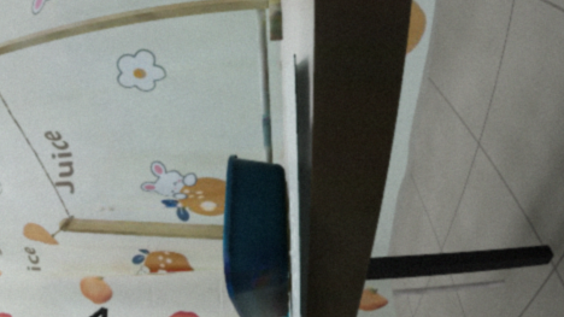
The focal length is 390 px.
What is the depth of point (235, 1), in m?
0.412
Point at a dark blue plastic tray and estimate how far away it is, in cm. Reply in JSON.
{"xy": [250, 274], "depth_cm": 37.3}
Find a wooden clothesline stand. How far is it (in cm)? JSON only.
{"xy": [275, 18], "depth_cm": 34.5}
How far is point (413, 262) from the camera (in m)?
0.896
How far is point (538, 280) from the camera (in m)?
0.955
